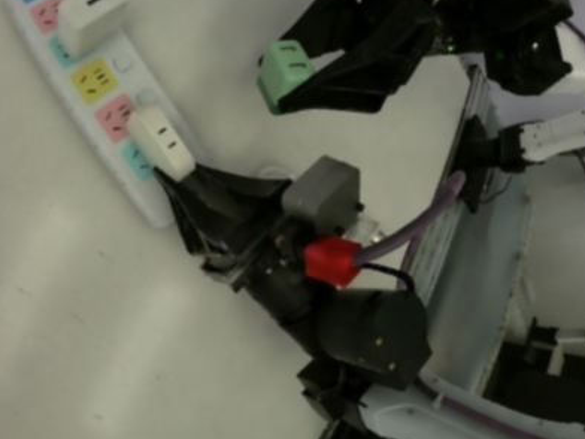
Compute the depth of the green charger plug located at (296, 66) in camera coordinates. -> Approx. 22.6 centimetres.
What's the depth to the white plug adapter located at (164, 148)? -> Approx. 23.1 centimetres.
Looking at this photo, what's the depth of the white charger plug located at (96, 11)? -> Approx. 19.2 centimetres.
